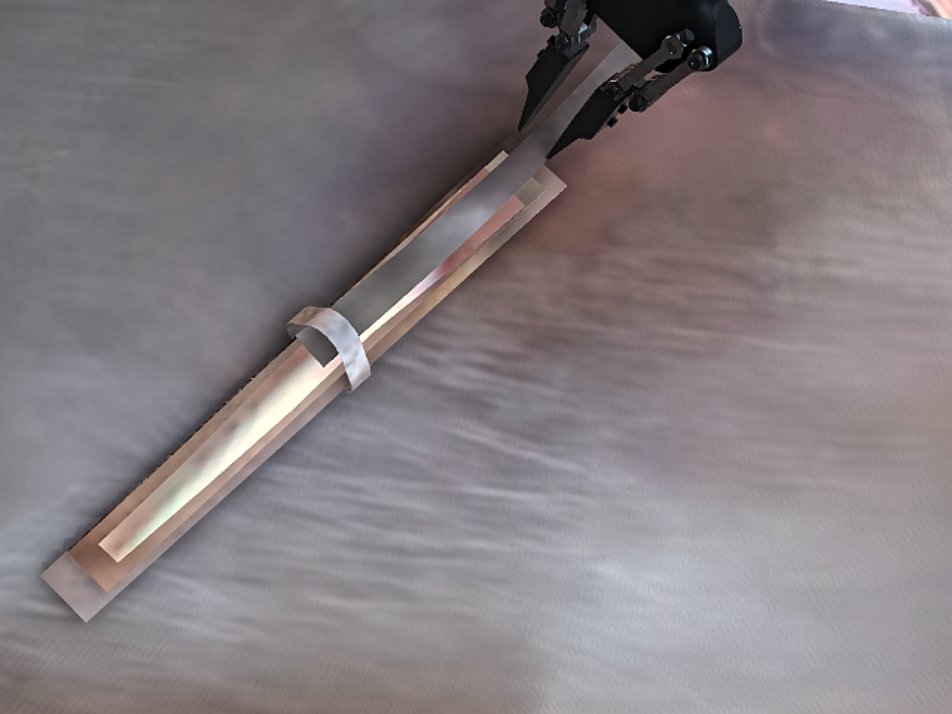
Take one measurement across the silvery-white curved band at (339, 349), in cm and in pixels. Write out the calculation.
Physical span ≈ 4.4 cm
Edge pixels: (301, 311), (367, 377)
Span in pixels = √((367 - 301)² + (377 - 311)²) = 93 px
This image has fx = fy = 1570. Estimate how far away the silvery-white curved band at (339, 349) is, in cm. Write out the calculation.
Distance = focal length × physical span / span in pixels = 1570 × 4.4 / 93 = 74.3 cm
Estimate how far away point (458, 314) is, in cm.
78.1
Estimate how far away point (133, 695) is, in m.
0.690
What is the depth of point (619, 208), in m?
0.819
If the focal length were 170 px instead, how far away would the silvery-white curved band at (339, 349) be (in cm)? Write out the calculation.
Distance = focal length × physical span / span in pixels = 170 × 4.4 / 93 = 8.0 cm
